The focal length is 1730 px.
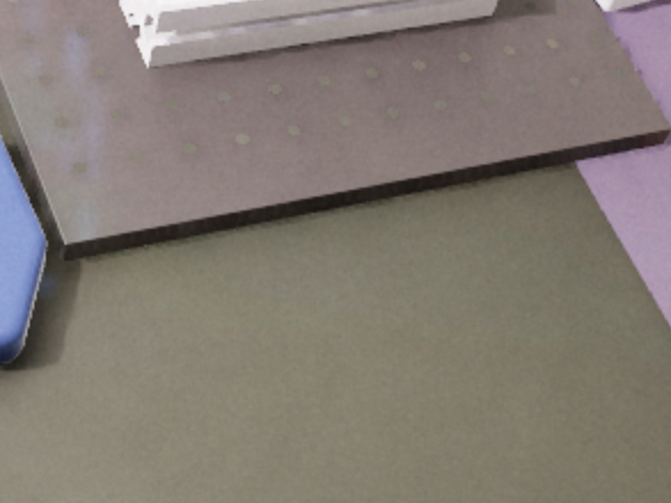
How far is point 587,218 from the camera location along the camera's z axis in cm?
80.8

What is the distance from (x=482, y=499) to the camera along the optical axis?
0.705 m

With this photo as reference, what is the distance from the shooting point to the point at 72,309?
2.349ft

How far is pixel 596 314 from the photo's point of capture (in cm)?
77.5

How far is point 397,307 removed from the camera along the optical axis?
2.470 ft

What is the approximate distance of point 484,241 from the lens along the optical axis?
2.578 ft

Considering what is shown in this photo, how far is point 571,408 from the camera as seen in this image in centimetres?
74.2

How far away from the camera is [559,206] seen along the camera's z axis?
808 mm
